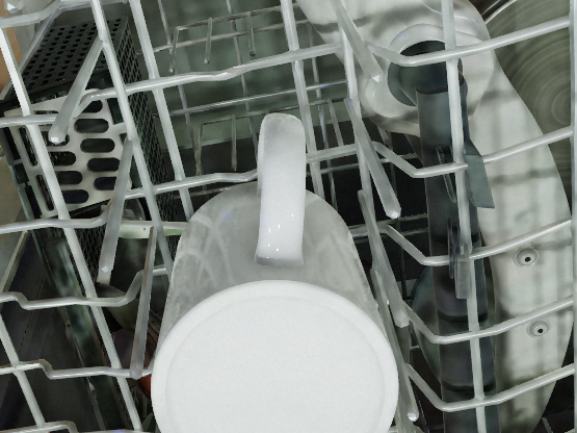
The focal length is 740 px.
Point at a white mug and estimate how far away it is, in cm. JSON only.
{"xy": [289, 381], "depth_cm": 24.4}
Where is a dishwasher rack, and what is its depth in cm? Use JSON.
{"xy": [456, 84], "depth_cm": 27.5}
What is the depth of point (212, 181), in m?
0.320
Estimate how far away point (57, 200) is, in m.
0.308
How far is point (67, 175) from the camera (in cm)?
60.0
